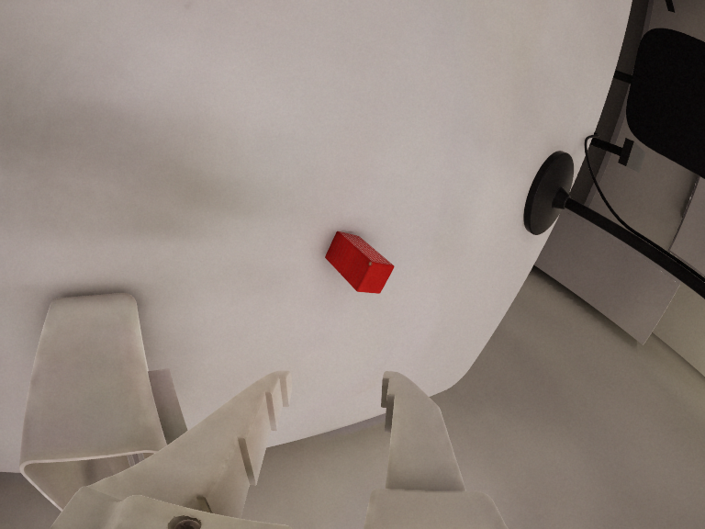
In camera coordinates, the red block at pixel (345,258) has a depth of 20.2 centimetres.
From the lens, the spot at pixel (591,288) is about 153.6 centimetres away.
Between the spot at pixel (198,199) and the spot at pixel (408,217), the one that lies farther from the camera is the spot at pixel (408,217).
The spot at pixel (620,288) and the red block at pixel (345,258) sit about 188.8 centimetres from each other.
The distance between the camera and the spot at pixel (292,182) comes out to 17.7 centimetres.
Ranking the spot at pixel (511,454) and the spot at pixel (324,41) by depth, the farther comes out as the spot at pixel (511,454).
The range from the camera to the spot at pixel (620,288) is 140.0 centimetres.
